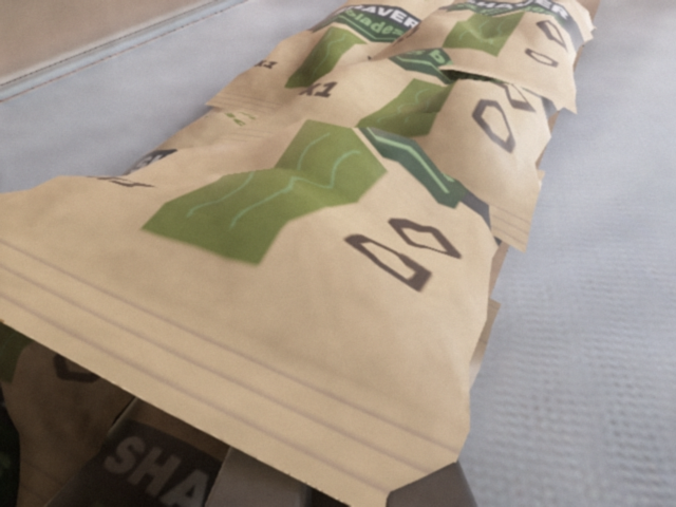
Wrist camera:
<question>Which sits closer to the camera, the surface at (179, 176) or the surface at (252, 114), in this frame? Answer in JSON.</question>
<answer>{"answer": "surface at (179, 176)"}</answer>
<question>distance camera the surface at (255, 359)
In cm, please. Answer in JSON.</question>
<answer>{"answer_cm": 4.2}</answer>
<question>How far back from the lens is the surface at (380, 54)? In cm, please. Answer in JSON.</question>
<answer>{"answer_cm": 15.9}</answer>
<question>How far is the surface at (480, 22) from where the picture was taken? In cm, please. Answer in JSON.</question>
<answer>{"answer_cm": 16.6}</answer>
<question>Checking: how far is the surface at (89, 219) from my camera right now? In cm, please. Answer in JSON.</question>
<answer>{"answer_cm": 5.6}</answer>
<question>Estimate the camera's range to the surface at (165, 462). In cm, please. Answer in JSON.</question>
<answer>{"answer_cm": 7.9}</answer>
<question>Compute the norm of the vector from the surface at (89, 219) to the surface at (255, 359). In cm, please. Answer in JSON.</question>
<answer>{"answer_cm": 2.9}</answer>
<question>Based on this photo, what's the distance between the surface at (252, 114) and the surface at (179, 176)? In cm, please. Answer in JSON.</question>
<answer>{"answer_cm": 10.3}</answer>
